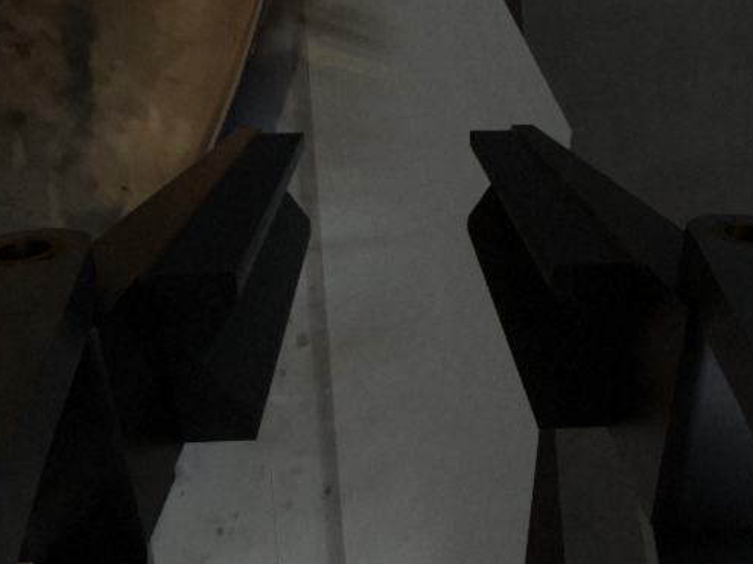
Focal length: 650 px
Robot, how far are your fingertips from the surface at (63, 99) (cm)? About 38.0 centimeters
fingertips—the surface at (196, 58) distance (cm)? About 44.9 centimeters
